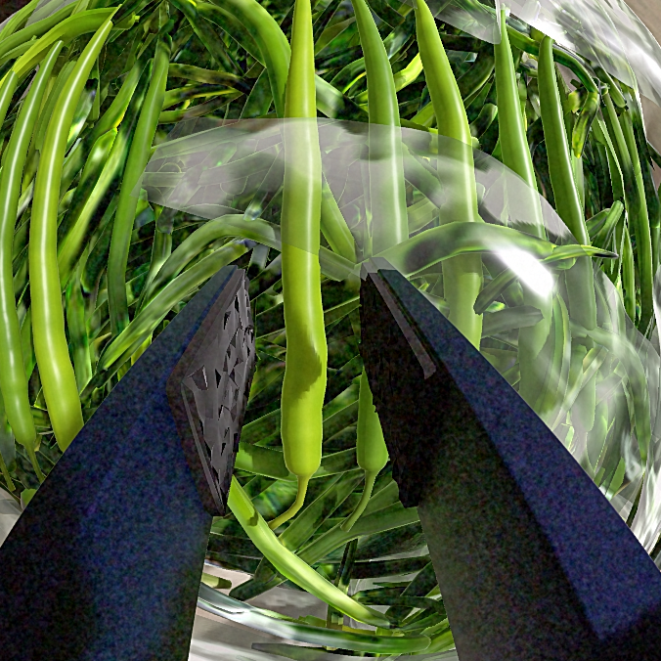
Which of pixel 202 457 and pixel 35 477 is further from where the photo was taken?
pixel 35 477

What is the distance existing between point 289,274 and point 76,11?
198 mm

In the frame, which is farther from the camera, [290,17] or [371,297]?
[290,17]

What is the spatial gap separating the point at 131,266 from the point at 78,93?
0.097m

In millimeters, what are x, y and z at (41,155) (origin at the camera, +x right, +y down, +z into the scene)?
(-115, -69, 100)

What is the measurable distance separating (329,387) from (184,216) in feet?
0.282

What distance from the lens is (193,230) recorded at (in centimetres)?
16.8

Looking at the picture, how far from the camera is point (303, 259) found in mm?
108

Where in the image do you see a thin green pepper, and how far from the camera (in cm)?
[508, 118], 11.0 cm

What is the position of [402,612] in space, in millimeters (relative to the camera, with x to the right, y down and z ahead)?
(38, 149, 149)

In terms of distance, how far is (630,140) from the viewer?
149 mm

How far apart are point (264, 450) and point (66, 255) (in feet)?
0.366

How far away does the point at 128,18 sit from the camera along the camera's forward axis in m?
0.109

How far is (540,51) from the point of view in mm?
112

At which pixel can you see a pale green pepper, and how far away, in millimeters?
(309,333), 110 millimeters

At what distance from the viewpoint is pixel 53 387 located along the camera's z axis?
106 millimetres

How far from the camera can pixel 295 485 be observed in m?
0.178

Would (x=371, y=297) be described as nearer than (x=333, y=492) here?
Yes

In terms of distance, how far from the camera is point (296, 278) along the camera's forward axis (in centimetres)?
10.8
